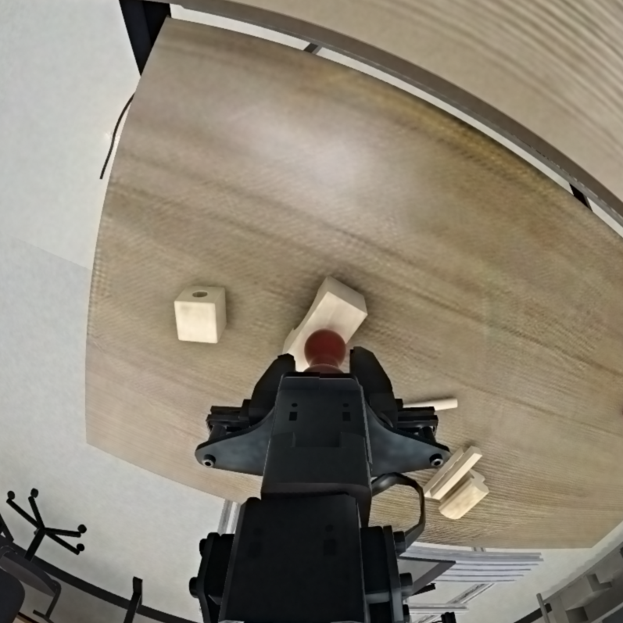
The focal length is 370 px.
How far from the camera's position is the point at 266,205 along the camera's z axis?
0.232 metres

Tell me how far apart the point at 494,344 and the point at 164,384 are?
27.3 cm

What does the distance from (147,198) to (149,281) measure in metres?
0.062

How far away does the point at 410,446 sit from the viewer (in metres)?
0.131

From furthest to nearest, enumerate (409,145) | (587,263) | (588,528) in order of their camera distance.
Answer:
1. (588,528)
2. (587,263)
3. (409,145)

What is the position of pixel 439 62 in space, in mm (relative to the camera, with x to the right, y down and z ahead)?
(34, -68, 82)

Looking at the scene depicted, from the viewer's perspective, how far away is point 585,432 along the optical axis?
1.010 feet

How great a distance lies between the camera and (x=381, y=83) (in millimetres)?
195

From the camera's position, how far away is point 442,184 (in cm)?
22.0

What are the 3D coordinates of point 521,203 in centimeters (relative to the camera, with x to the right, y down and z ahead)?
(14.4, -7.5, 22.0)

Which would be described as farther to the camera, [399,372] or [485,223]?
[399,372]

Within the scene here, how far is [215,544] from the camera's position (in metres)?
0.073

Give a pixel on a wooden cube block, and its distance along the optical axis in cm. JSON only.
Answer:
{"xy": [198, 301], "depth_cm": 23.3}

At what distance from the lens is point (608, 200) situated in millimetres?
101

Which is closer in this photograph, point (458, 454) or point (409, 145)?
point (409, 145)

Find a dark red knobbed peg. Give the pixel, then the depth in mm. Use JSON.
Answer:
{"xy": [317, 356], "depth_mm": 201}

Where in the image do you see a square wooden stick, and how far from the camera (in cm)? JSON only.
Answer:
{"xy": [457, 473], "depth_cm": 30.3}

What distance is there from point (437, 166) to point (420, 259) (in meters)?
0.064

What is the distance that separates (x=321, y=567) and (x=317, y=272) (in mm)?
202

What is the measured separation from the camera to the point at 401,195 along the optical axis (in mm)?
225
